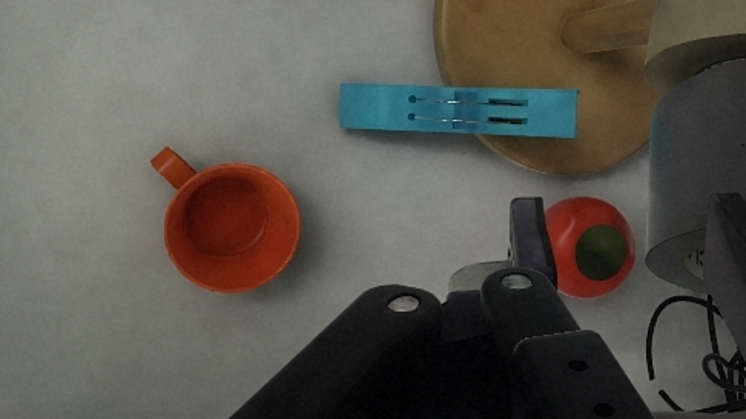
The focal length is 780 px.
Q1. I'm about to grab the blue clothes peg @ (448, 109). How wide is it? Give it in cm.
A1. Around 2.2 centimetres across.

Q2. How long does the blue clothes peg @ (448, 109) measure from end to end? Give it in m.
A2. Maybe 0.120 metres.

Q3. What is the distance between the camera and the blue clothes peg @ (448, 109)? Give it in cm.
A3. 38.3 centimetres.

